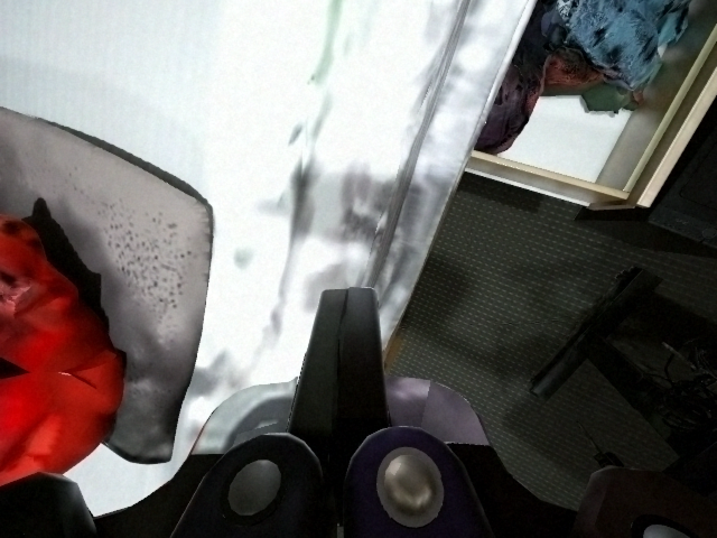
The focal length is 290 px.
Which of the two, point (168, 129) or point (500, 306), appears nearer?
point (168, 129)

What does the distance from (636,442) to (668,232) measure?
3.257 ft

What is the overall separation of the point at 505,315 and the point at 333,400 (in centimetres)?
138.3

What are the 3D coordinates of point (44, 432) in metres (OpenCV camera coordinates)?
(-0.224, 0.116, 0.206)

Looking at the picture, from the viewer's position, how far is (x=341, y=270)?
21.6 centimetres

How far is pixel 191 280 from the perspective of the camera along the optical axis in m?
0.209

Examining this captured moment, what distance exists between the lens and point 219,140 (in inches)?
7.82

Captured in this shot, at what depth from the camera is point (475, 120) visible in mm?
221

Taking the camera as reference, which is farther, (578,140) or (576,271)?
(576,271)

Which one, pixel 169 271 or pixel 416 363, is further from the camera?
pixel 416 363

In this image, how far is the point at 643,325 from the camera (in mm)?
1094

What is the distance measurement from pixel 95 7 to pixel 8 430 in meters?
0.314

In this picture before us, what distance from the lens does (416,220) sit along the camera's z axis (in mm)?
242

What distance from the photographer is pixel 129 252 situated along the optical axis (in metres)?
0.210

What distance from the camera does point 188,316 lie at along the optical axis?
0.714 ft

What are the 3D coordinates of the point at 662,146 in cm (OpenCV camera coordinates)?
(48.2, -19.4, 45.8)

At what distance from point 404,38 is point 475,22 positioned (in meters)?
0.073
